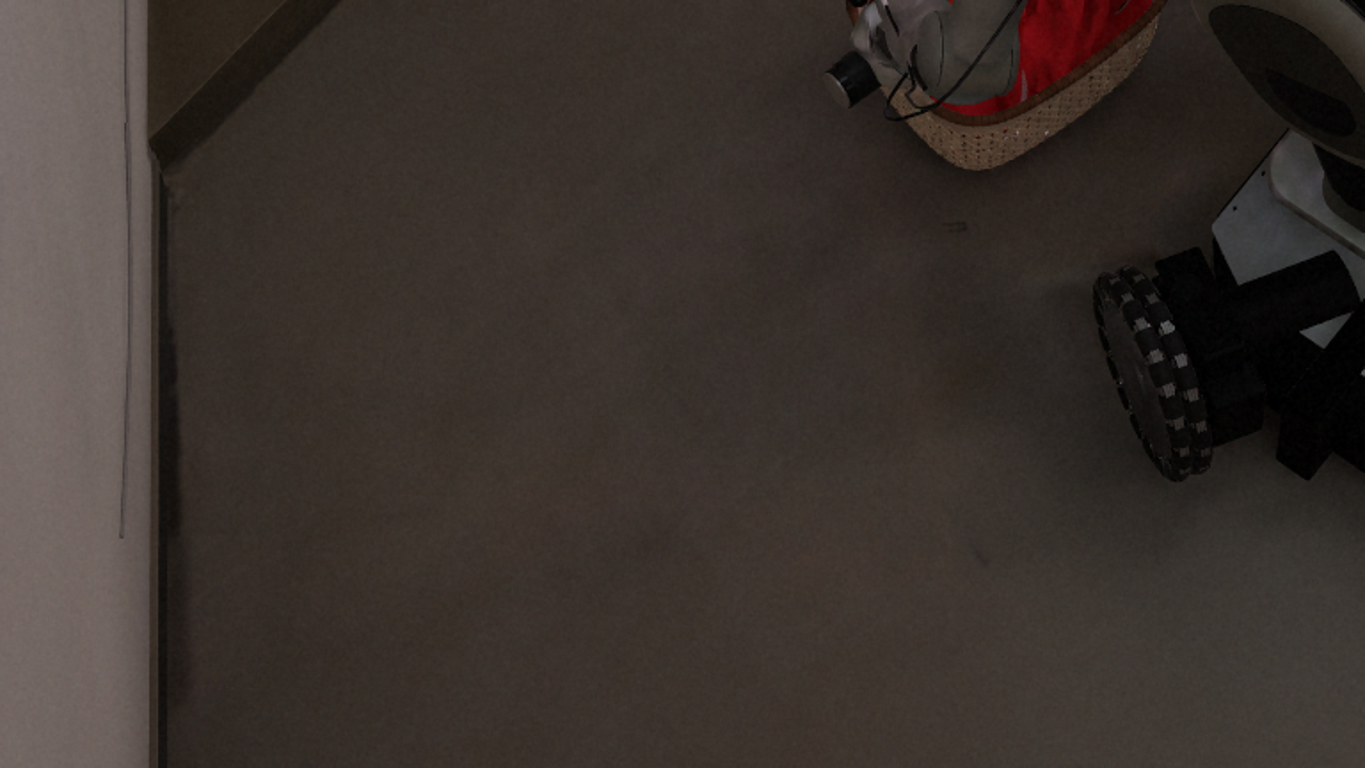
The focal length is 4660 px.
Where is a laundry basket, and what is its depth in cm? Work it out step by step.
Position in the image: (1022, 114)
Edges: (935, 151), (1147, 48)
Size in pixels = sqrt((1147 - 935)**2 + (151 - 48)**2) = 236 px
True size ~ 23.0 cm
Distance = focal length * true size / size in pixels = 4660 * 23.0 / 236 = 454.2 cm
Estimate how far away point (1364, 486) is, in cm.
438.8
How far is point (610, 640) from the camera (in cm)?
437.2
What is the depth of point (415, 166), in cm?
459.3
